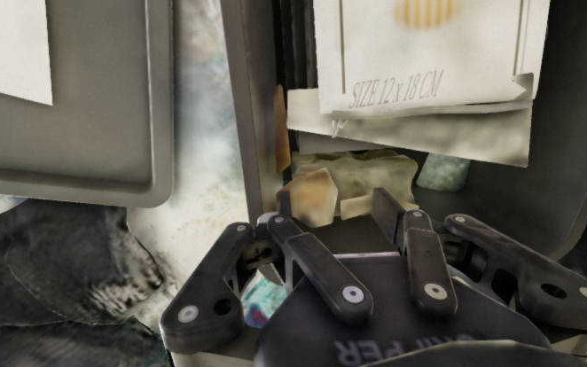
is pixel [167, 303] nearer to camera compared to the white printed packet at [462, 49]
No
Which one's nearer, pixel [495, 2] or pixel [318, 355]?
Pixel [318, 355] is the nearer one.
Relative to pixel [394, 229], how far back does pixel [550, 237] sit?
by 2.2 inches
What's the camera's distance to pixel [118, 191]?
Somewhere near 9.4 inches.
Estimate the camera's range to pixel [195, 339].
Maybe 2.7 inches.
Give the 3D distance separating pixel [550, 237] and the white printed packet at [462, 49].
It's about 6.6 inches.
